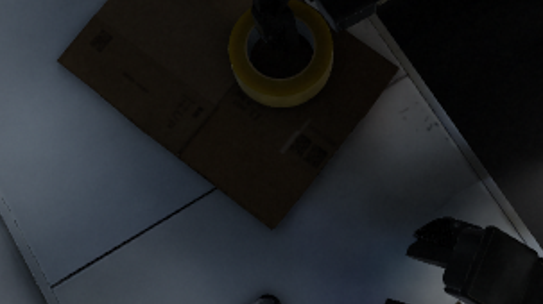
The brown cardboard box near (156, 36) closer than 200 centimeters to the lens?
yep
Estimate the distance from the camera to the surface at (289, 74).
108.2 centimeters
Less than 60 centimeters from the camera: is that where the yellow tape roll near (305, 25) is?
nope
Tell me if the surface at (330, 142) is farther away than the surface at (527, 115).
nope
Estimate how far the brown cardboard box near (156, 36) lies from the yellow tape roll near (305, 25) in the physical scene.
18.5 centimeters
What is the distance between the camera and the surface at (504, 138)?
134.1 centimeters
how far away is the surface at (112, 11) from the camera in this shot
111.4 centimeters
